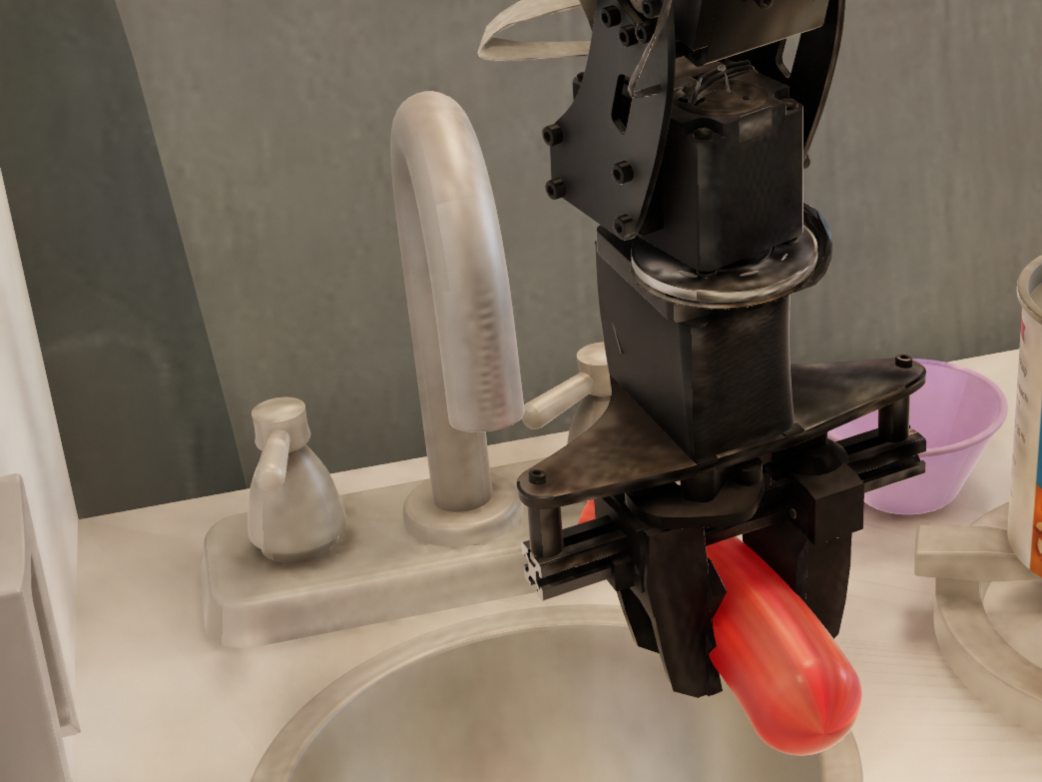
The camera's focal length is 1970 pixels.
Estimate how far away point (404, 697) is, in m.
0.57
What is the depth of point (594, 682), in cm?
58.4
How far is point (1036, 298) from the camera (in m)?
0.54
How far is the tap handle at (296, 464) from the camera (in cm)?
59.7
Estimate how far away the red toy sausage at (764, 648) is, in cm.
44.0
